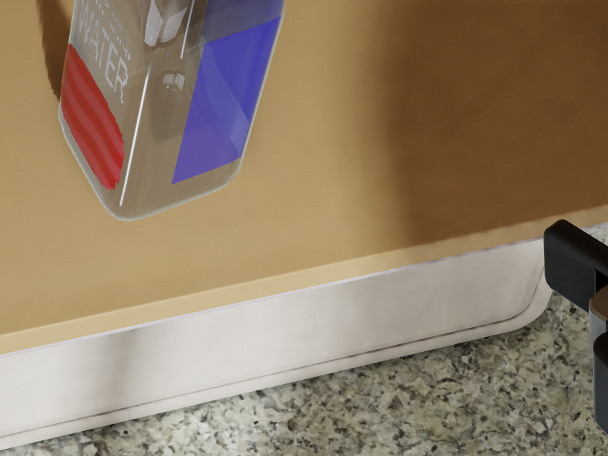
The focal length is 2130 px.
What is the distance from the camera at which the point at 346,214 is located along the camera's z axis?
2.873 feet

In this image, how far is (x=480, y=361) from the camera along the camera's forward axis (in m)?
1.562

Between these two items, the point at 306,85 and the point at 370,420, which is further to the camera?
the point at 370,420

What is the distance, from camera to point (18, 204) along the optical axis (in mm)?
850

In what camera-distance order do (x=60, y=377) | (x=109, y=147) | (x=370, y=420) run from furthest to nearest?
(x=370, y=420)
(x=60, y=377)
(x=109, y=147)

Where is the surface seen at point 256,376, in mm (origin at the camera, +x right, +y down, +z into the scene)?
(-34, 105, 1503)

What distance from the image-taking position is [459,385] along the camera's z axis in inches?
60.98

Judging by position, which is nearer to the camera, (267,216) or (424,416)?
(267,216)

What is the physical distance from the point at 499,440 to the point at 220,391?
205 mm

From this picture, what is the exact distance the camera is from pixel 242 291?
85.5cm

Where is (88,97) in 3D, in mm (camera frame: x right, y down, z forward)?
(-82, -50, 815)

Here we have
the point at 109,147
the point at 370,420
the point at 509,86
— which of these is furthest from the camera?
the point at 370,420

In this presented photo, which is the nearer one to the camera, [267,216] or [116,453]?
[267,216]

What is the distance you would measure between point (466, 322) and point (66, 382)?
12.00 inches

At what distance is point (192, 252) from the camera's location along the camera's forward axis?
2.799 feet

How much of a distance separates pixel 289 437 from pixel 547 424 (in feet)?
0.627

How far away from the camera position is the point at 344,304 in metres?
1.466

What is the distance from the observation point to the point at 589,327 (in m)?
0.561

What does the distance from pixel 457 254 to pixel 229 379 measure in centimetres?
61.7

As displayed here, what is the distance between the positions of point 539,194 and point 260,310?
555mm

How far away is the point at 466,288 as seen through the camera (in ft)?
4.944

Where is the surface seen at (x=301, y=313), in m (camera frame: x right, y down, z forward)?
(-0.001, 0.059, 1.456)
